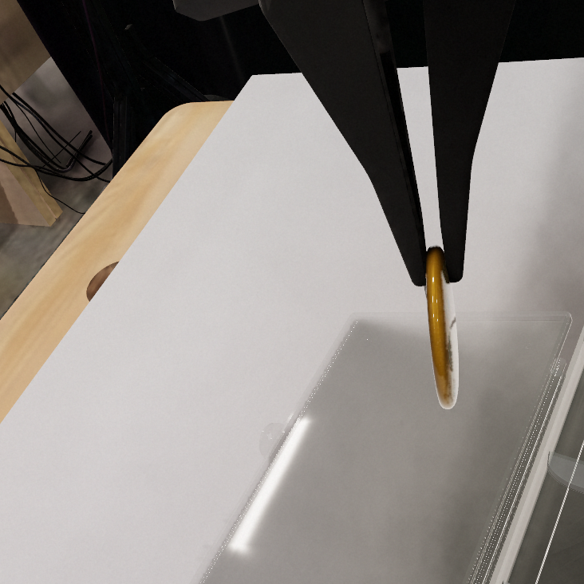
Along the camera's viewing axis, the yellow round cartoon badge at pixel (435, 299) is 14.6 cm out.
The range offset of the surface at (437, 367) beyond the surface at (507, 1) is 2.4 cm.
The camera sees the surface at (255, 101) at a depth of 56.1 cm.
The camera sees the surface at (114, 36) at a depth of 138.1 cm.
